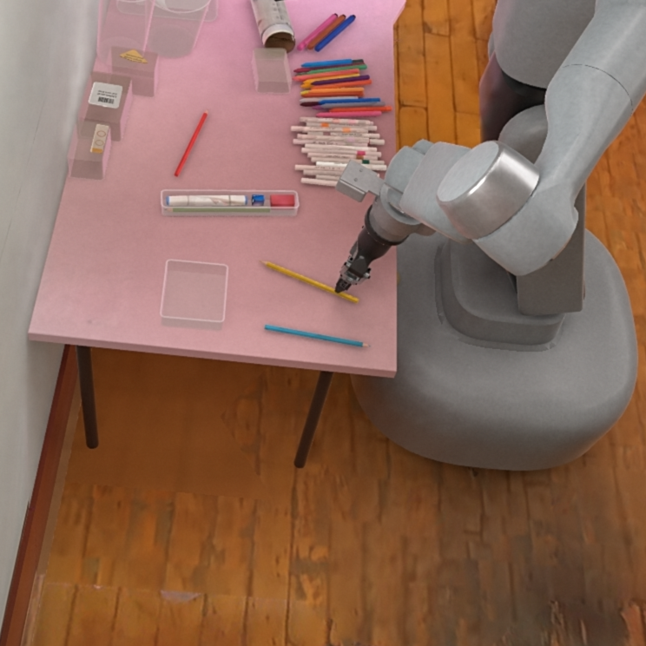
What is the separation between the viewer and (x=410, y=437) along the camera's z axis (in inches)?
72.80

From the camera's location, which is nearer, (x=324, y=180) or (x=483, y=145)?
(x=483, y=145)

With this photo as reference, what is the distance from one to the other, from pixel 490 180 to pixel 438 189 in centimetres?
8.7

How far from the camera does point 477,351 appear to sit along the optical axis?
5.909 ft

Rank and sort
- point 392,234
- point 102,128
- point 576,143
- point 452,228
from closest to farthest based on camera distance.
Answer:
1. point 576,143
2. point 452,228
3. point 392,234
4. point 102,128

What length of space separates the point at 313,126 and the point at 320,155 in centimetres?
7.2

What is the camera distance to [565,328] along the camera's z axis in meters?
1.859

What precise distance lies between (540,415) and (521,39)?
73.9 centimetres

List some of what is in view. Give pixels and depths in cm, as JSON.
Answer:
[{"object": "translucent box", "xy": [102, 104], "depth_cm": 162.7}, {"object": "white tube", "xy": [276, 25], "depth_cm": 178.1}, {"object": "clear plastic box", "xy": [192, 308], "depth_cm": 148.4}, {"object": "clear container", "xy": [115, 29], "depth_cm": 166.2}]

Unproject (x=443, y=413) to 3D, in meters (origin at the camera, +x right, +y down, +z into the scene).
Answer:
(0.217, 0.164, 1.761)

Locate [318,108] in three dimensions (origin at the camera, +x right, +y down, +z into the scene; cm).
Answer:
(-0.8, -38.8, 175.4)

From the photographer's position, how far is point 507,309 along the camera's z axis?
1771mm

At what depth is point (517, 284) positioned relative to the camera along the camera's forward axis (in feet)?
5.595

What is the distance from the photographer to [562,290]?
170.1 cm

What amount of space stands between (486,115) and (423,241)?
1.675 feet

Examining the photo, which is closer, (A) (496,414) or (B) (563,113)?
(B) (563,113)

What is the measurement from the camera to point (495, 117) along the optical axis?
1424mm

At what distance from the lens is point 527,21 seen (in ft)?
4.120
